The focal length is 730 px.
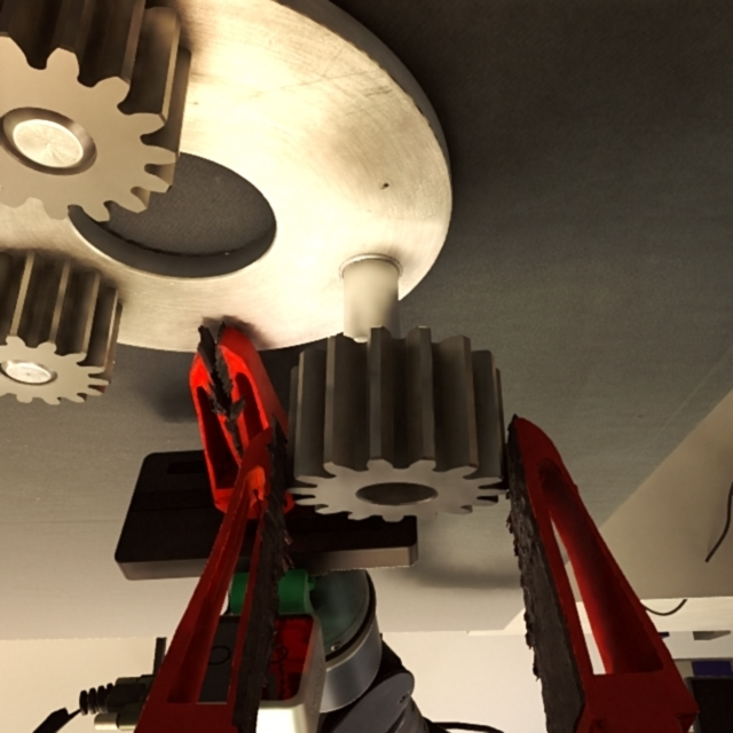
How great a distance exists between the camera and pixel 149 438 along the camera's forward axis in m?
0.33

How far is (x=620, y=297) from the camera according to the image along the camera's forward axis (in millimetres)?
231

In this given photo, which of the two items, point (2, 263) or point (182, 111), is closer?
point (182, 111)

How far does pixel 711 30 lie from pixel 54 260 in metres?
0.16

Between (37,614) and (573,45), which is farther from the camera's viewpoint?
(37,614)

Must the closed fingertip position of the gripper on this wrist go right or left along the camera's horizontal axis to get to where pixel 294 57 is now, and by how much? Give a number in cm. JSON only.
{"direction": "left", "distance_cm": 1.9}

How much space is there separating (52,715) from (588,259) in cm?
22.0

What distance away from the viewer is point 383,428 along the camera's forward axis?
124mm

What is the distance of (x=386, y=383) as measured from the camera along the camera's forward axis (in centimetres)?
12.9

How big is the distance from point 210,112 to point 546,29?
0.07 metres

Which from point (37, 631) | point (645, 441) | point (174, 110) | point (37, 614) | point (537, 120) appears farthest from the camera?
point (37, 631)

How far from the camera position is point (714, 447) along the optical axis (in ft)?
4.26

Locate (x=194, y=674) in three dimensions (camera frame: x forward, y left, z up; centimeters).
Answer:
(11.3, 2.7, -4.7)

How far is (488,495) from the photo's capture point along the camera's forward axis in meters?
0.14

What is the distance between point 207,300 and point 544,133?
0.10 m

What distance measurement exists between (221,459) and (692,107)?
180 millimetres

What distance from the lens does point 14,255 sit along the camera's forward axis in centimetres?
19.3

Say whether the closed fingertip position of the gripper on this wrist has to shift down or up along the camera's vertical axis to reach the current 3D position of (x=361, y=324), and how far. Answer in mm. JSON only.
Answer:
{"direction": "up", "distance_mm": 21}

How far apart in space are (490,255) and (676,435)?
179 millimetres

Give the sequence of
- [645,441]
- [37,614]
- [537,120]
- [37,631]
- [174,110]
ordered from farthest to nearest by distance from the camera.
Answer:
[37,631], [37,614], [645,441], [537,120], [174,110]

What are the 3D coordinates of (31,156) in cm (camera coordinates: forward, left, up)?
(12.5, 5.7, 3.6)

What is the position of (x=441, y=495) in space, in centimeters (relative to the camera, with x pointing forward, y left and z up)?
(14.0, -1.4, -2.5)

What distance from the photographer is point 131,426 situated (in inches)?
12.55

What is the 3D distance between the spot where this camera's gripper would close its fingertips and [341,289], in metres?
0.07

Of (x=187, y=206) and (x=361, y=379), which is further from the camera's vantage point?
(x=187, y=206)

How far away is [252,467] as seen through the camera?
138mm

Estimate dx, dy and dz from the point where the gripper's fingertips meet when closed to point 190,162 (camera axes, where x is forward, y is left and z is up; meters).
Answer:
(0.027, 0.047, 0.059)
